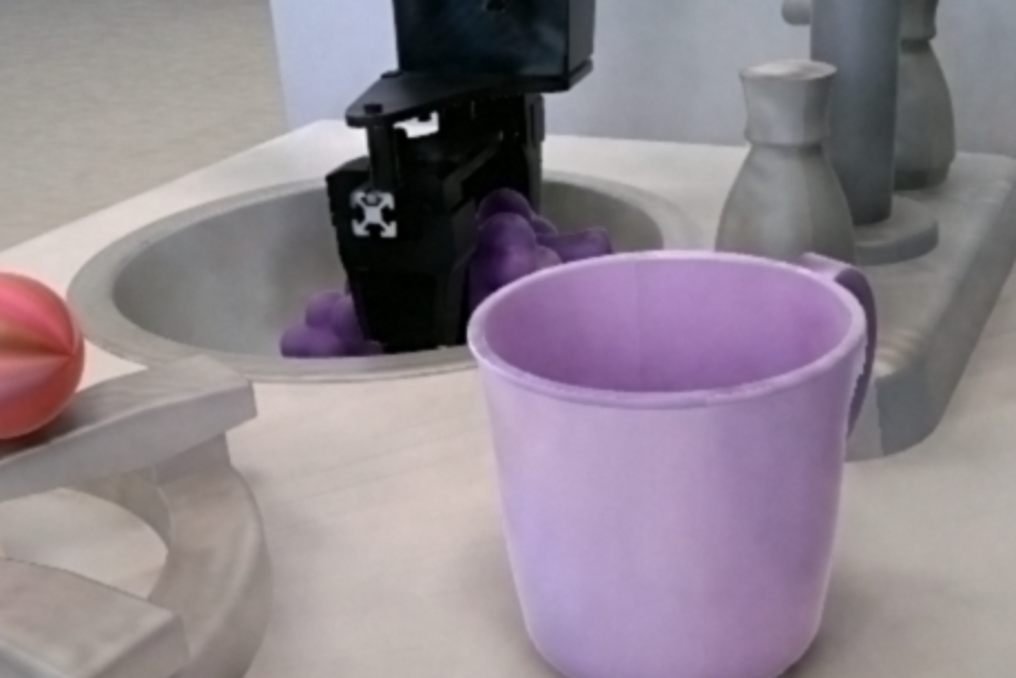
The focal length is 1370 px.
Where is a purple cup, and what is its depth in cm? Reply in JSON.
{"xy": [687, 479], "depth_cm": 16.2}
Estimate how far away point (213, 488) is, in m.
0.221
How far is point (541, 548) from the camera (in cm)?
17.5
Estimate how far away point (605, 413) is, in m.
0.158
